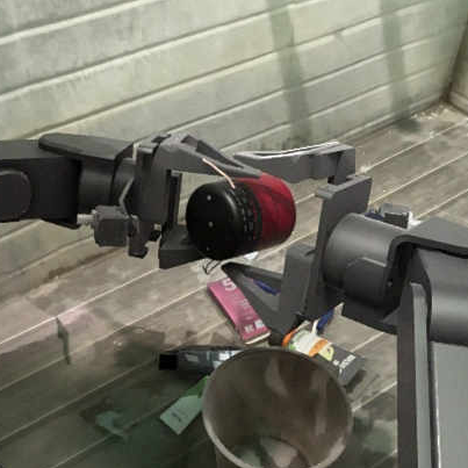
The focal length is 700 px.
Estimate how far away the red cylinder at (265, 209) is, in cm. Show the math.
Actual span ≈ 6.2 cm
Edges: (260, 175), (272, 247)
Apparent span = √((272 − 260)² + (247 − 175)²) = 73 px
Depth = focal length × actual span / apparent span = 700 × 6.2 / 73 = 59.5 cm
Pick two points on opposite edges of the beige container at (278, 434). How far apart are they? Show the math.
Actual span ≈ 13.2 cm
Edges: (215, 449), (352, 417)
Apparent span = √((352 − 215)² + (449 − 417)²) = 141 px
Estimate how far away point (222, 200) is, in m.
0.560
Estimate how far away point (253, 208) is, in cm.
56.7
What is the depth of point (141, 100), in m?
0.876
